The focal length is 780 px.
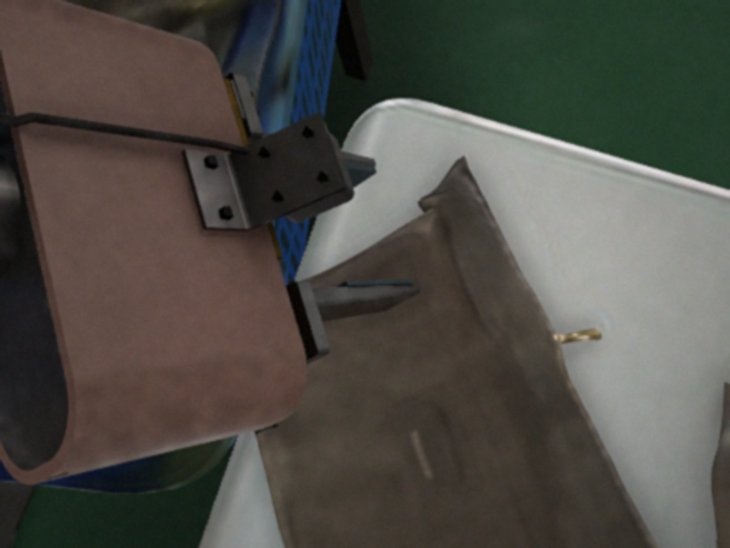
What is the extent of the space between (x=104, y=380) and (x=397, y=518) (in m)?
0.18

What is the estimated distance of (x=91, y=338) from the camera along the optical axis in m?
0.20

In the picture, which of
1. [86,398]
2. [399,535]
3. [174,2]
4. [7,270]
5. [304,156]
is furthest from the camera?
[174,2]

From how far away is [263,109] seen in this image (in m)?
0.42

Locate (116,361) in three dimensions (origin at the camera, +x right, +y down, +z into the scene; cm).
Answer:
(-6.4, 2.2, 20.0)

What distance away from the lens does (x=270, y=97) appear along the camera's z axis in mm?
426

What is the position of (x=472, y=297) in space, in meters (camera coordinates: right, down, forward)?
(0.048, 0.011, 0.350)

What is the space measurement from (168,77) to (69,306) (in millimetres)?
95

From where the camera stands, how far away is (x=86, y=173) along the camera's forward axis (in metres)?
0.22

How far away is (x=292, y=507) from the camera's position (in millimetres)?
340

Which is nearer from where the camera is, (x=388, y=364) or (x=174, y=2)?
(x=388, y=364)

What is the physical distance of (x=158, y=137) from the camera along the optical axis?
0.772ft

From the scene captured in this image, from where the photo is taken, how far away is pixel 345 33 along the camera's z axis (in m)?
1.09

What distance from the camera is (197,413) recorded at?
0.22 meters

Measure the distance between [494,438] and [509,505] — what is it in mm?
28

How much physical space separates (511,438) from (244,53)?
0.24 metres

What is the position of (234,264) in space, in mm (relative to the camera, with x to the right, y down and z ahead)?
(-41, -3, 244)

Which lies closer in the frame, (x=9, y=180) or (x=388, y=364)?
(x=9, y=180)

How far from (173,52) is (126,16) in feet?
0.69

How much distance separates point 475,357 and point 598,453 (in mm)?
64

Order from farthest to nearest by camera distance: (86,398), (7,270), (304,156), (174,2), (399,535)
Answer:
1. (174,2)
2. (399,535)
3. (304,156)
4. (7,270)
5. (86,398)

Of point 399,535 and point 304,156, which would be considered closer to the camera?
point 304,156

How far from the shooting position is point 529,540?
0.33 m
